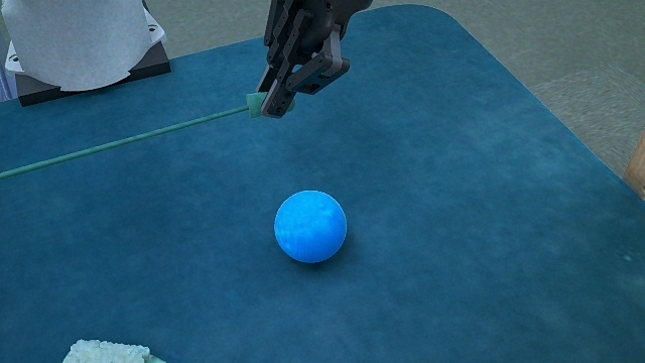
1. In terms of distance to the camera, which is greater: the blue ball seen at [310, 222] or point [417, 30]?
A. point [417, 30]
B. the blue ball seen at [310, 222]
A
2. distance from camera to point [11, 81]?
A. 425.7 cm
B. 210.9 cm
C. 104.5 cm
C
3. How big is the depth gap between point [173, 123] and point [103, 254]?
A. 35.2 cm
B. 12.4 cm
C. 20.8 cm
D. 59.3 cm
B
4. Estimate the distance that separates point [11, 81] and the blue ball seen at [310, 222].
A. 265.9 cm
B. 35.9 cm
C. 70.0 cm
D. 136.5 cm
C
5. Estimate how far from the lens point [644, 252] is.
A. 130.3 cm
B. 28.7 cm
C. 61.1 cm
C
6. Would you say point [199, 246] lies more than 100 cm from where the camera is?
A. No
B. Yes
A
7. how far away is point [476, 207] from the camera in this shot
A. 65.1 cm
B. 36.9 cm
A
